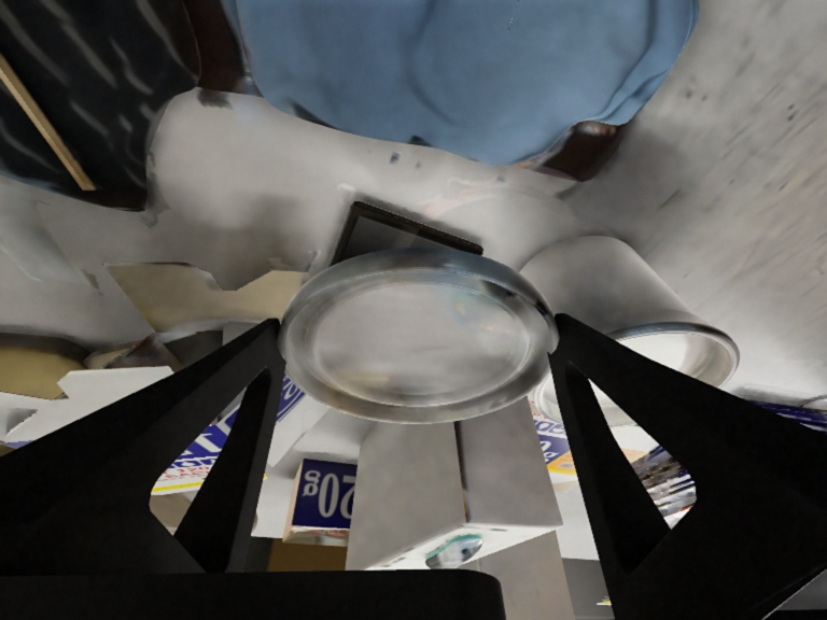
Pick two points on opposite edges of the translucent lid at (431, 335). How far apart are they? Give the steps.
Actual span ≈ 8.1 cm
Edges: (277, 335), (558, 335)
Span in the image = 558 − 277 = 281 px
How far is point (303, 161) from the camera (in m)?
0.18
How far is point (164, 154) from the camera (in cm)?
17.7
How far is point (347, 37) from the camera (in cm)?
13.3
